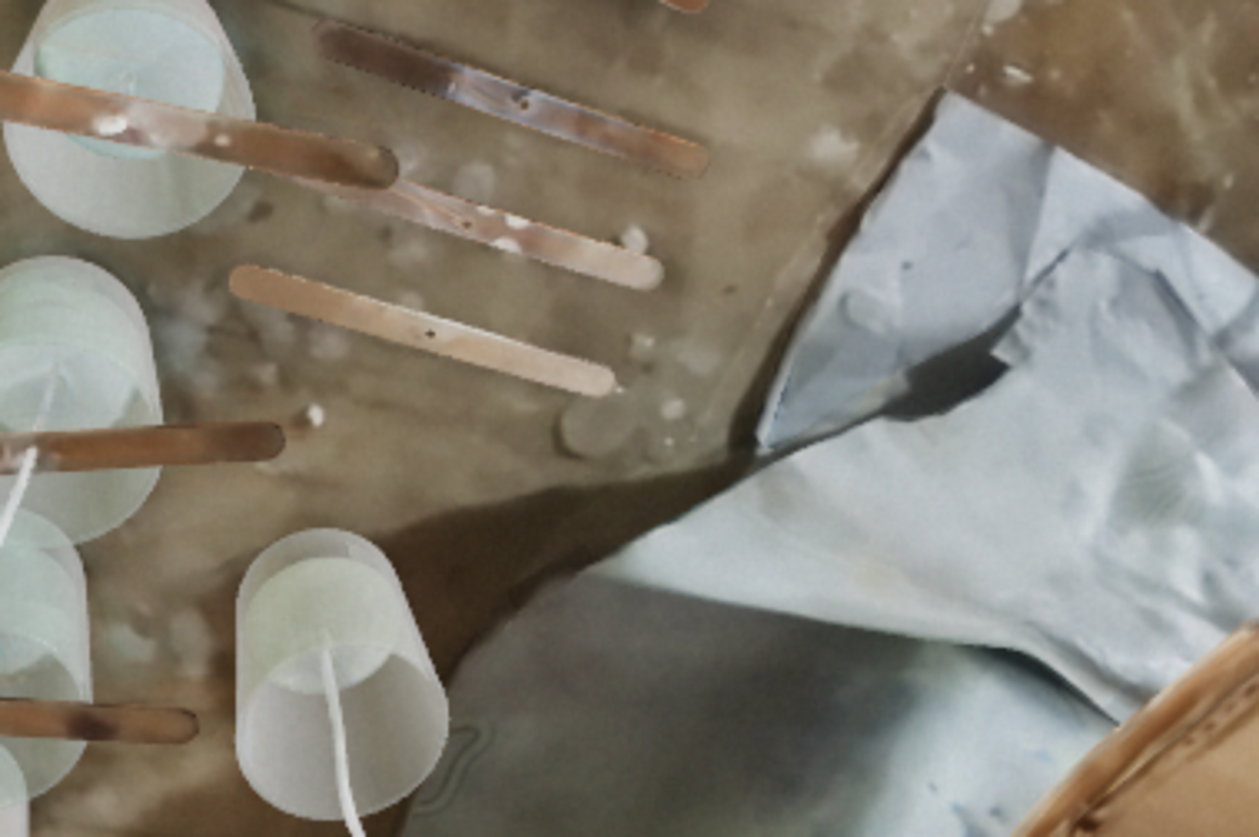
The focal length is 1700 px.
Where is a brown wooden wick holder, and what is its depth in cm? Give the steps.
Pixel: (280, 287)
Opposite edges: (229, 275), (614, 385)
Size in the image = sqrt((614 - 229)**2 + (385 - 275)**2) = 400 px
Physical size ~ 11.9 cm
Depth = focal length * physical size / size in the image = 1700 * 11.9 / 400 = 50.6 cm
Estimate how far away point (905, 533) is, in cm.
46.1
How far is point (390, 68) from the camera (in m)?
0.461
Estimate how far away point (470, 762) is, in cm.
52.8
